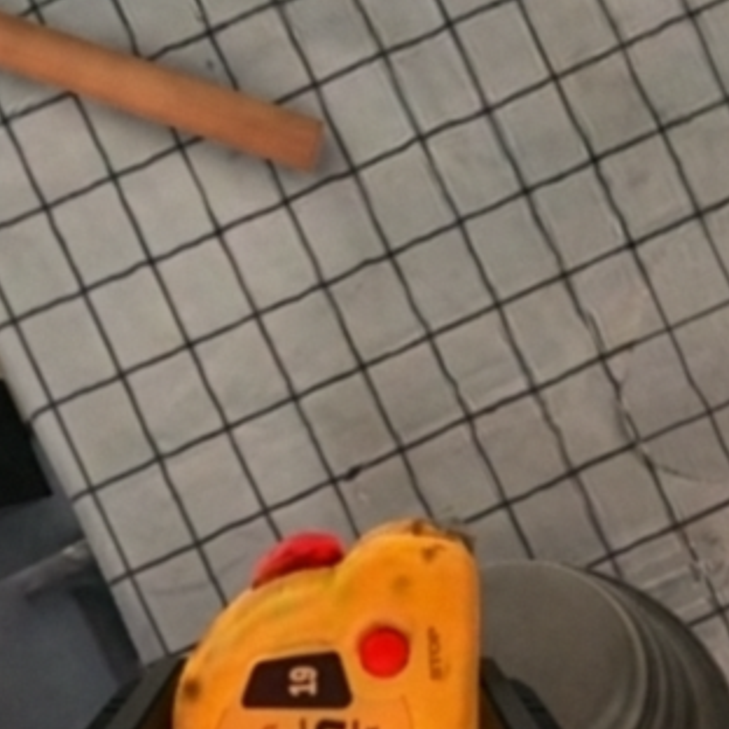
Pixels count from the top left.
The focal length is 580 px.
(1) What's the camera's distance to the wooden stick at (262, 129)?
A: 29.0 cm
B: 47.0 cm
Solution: A: 29.0 cm
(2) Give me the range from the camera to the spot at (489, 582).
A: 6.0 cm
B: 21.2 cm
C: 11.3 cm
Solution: B: 21.2 cm
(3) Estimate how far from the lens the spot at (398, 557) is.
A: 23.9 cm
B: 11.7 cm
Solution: B: 11.7 cm
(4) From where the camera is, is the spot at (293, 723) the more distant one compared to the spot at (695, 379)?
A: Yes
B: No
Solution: B: No
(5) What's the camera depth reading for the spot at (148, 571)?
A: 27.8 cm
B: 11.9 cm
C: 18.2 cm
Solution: A: 27.8 cm
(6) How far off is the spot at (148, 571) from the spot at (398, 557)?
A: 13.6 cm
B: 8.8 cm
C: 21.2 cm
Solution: C: 21.2 cm
